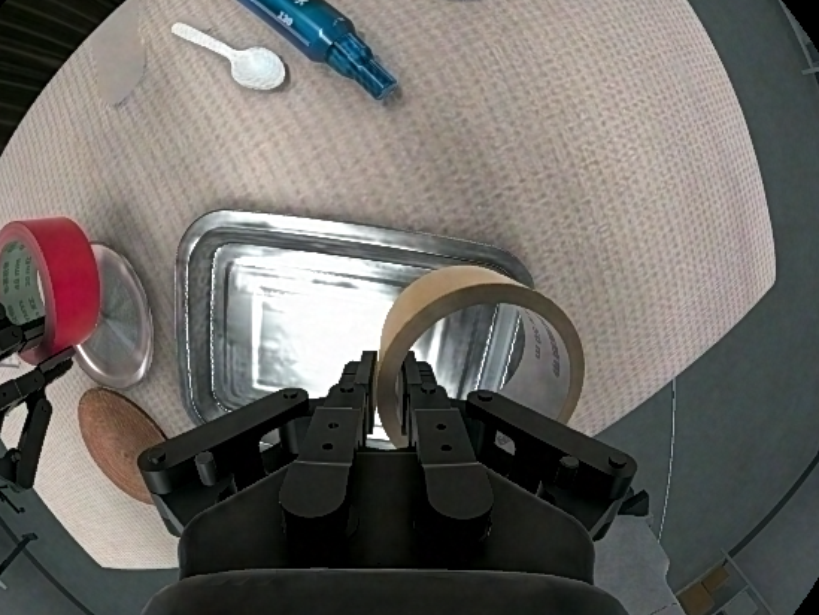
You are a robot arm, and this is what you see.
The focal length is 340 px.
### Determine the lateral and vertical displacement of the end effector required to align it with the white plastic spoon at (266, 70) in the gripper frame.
90 mm left / 188 mm up.

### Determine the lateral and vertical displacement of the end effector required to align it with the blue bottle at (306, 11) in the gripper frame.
52 mm left / 212 mm up.

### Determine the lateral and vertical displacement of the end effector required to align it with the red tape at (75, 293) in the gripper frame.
202 mm left / 39 mm up.

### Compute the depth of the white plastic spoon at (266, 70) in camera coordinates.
~196 mm.

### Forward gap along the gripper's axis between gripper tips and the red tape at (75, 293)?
~16 mm.

